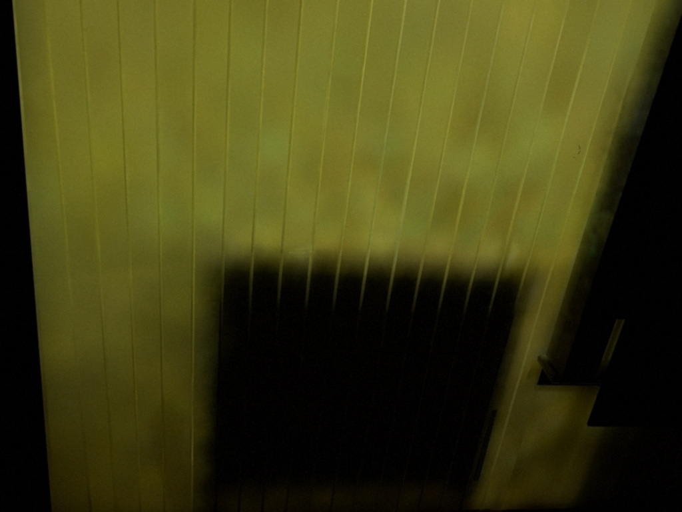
The distance from the surface at (x=106, y=428) to the surface at (x=398, y=447) is 3ft.
The vector from the surface at (x=461, y=11) to the surface at (x=72, y=141) has a length of 3ft.
The image puts the surface at (x=40, y=400) at a depth of 6ft.
